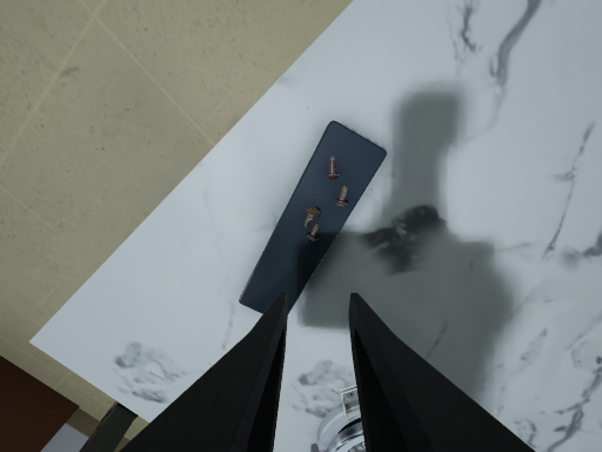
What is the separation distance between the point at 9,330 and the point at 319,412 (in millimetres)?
1917

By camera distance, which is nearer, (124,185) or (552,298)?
(552,298)

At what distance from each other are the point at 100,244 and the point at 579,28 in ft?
4.59

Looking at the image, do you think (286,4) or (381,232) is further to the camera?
(286,4)

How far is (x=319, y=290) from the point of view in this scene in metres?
0.16

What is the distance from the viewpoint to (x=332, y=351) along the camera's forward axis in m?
0.17

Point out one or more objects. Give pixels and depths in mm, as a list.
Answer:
- black cover (360,161): 119 mm

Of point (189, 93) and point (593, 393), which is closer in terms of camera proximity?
point (593, 393)

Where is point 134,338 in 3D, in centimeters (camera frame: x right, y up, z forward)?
(-12.5, -8.4, 17.9)

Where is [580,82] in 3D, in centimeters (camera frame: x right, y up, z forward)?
(13.1, 6.7, 11.2)

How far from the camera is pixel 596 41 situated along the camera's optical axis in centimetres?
10.6

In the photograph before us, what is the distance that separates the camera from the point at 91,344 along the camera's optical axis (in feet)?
0.60

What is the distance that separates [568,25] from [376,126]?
0.291ft

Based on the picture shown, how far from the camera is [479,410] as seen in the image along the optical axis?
47mm

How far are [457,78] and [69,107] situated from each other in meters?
1.25

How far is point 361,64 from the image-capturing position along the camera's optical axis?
0.11 metres

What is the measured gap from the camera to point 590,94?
0.11 meters

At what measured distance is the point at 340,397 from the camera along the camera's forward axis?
0.621 feet
